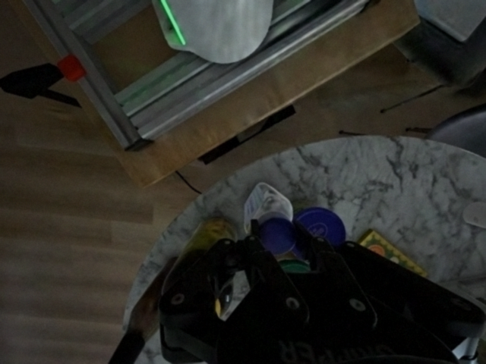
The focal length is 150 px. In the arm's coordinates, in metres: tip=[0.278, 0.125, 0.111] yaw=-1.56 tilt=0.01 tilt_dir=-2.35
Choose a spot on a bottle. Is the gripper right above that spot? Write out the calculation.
Bottle: at (267, 197)
Where the gripper would land: (260, 197)
Error right in the picture ≈ -0.005 m (measured in the arm's xy plane; from this camera angle, the point appears right of the landing spot)
Error up in the picture ≈ 0.028 m
Picture right, in the arm's axes = (cos(yaw), sin(yaw)) = (cos(-1.56), sin(-1.56)) = (0.011, -1.000)
Picture up, in the arm's axes = (-sin(yaw), cos(yaw)) = (1.000, 0.011)
Move = error right × picture right + error up × picture up = -0.005 × (0.011, -1.000) + 0.028 × (1.000, 0.011) = (0.028, 0.005) m
Goal = tip + move = (0.278, 0.125) + (0.028, 0.005) = (0.306, 0.130) m
Length of the move = √(0.028² + 0.005²) = 0.028 m
Lined up (within 0.02 m)? 0.028 ≥ 0.02, so no
